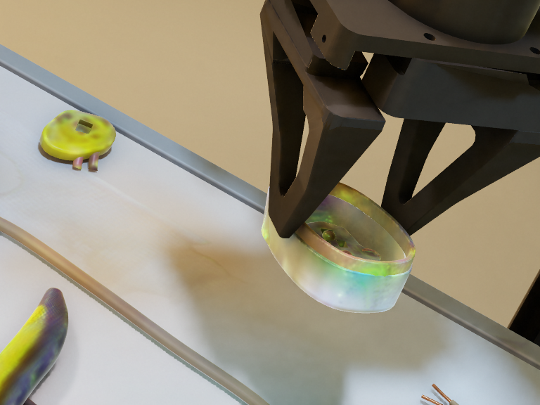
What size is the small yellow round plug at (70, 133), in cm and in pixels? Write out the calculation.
Physical size ≈ 2.8 cm
Opposite edges: (49, 122), (106, 151)
Size in the image = sqrt((106 - 49)^2 + (151 - 122)^2) = 64 px
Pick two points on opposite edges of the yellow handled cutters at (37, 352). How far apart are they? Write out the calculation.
Physical size ≈ 1.7 cm
Opposite edges: (15, 336), (53, 364)
Size in the image = sqrt((53 - 15)^2 + (364 - 336)^2) = 47 px
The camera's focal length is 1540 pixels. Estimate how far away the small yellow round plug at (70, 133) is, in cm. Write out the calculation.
Depth = focal length * physical size / size in the image = 1540 * 2.8 / 64 = 67.4 cm
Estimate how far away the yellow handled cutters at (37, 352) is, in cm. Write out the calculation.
Depth = focal length * physical size / size in the image = 1540 * 1.7 / 47 = 55.7 cm
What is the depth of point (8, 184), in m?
0.645
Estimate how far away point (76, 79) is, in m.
2.154
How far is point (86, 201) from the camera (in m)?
0.653
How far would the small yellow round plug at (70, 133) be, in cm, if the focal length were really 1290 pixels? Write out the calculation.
Depth = focal length * physical size / size in the image = 1290 * 2.8 / 64 = 56.4 cm
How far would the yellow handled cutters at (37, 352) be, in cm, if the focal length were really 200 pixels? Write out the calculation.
Depth = focal length * physical size / size in the image = 200 * 1.7 / 47 = 7.2 cm
